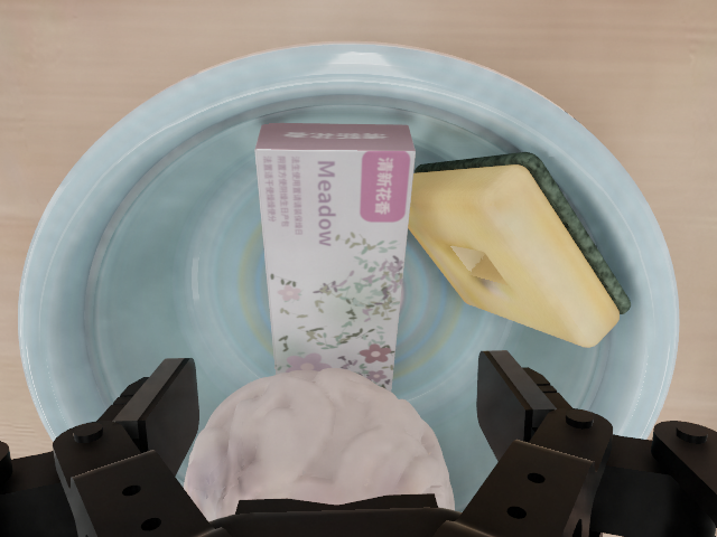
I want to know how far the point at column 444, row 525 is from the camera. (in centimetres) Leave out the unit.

7

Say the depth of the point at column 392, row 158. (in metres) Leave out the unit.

0.17

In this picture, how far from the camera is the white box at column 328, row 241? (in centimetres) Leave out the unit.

19

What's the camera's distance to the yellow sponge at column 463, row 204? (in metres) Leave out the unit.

0.17

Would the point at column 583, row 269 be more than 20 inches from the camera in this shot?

No

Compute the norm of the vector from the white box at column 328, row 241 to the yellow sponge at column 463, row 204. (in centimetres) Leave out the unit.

5

